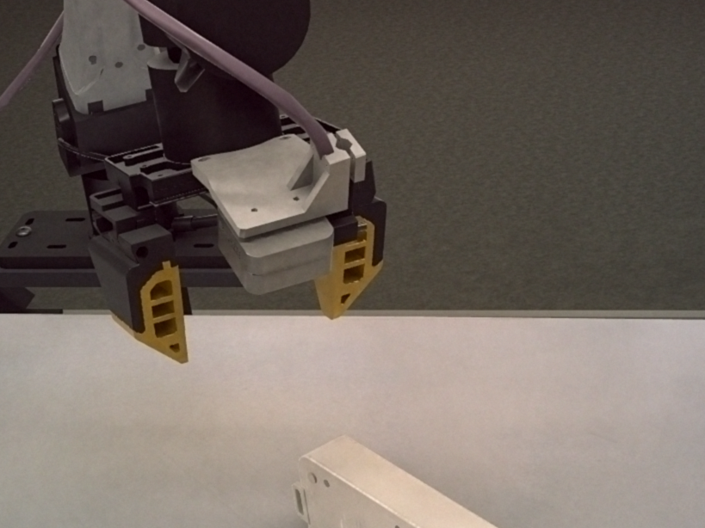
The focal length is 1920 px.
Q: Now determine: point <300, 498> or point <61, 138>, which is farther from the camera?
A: point <61, 138>
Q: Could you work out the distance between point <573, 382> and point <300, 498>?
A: ~0.213 m
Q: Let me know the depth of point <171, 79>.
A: ~0.871 m
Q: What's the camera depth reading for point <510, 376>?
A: ~1.166 m
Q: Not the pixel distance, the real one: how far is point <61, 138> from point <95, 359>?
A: ~0.156 m
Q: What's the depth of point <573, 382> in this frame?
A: ~1.152 m
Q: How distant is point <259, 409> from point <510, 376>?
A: ~0.154 m
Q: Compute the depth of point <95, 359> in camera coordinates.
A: ~1.246 m
